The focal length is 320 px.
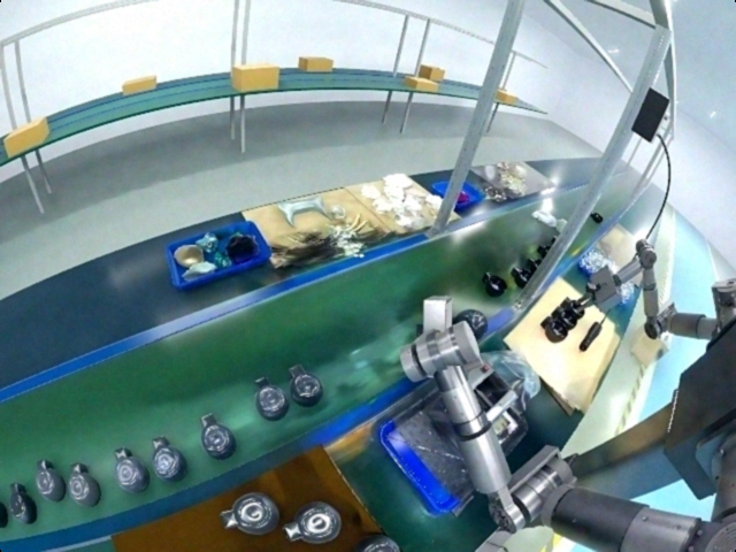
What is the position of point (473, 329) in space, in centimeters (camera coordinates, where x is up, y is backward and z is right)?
(-11.6, -65.3, 22.8)

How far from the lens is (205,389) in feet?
2.131

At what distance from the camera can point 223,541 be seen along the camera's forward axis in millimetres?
367

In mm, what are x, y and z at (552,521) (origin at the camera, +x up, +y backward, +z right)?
(-350, -298, 263)

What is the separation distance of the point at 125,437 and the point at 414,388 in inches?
28.41

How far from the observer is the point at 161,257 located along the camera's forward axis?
35.41 inches

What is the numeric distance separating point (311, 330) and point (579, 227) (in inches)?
31.88

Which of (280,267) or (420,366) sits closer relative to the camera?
(420,366)

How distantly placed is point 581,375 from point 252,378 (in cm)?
98.3

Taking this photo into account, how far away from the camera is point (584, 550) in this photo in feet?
3.144

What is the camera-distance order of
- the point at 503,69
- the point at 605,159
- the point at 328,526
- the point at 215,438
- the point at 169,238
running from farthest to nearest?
the point at 169,238 → the point at 503,69 → the point at 605,159 → the point at 215,438 → the point at 328,526

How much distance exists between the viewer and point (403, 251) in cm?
113.5

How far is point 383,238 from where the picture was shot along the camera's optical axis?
1.162 meters

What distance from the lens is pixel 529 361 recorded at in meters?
0.836

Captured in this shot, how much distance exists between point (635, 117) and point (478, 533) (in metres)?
1.039

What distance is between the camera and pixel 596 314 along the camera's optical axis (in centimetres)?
105.3

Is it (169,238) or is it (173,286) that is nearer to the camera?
(173,286)
